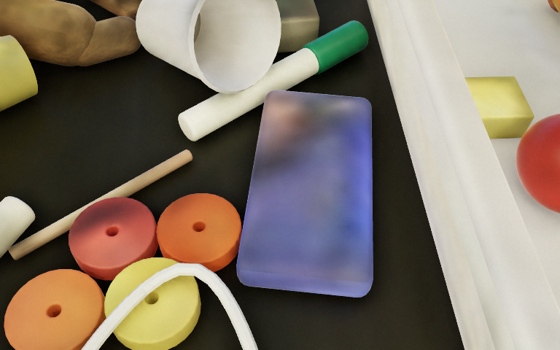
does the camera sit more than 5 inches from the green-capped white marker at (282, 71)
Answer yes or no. Yes.
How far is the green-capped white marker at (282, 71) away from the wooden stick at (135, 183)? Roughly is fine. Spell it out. Four inches.
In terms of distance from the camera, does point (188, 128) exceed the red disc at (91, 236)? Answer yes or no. Yes.
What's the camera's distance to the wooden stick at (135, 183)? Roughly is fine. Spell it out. Ten inches.
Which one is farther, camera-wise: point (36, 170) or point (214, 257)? Point (36, 170).
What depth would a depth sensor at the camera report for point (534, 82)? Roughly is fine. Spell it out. Twelve inches.
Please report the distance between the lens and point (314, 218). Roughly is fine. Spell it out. Nine inches.
